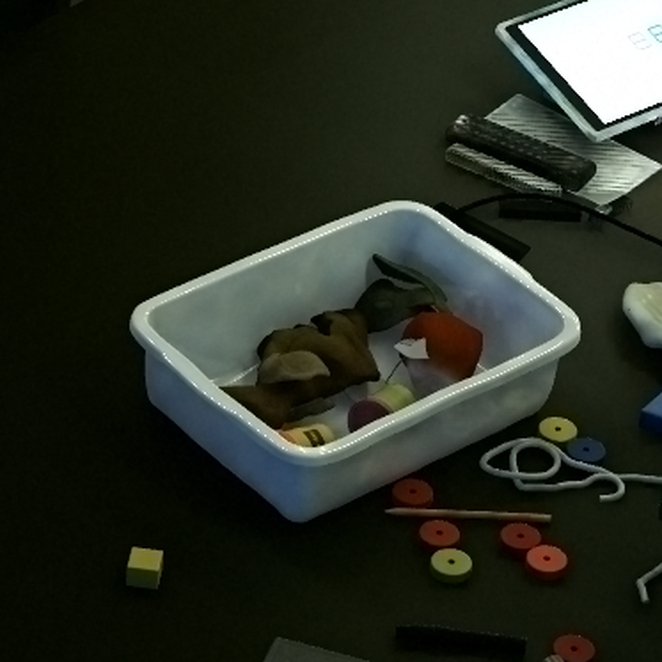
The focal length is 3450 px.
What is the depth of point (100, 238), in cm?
343.3
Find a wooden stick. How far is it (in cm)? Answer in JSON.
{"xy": [444, 513], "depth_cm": 311.5}
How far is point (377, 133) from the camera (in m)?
3.649
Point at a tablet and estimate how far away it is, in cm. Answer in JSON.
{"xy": [622, 64], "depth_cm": 370.0}
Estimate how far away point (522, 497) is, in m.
3.157
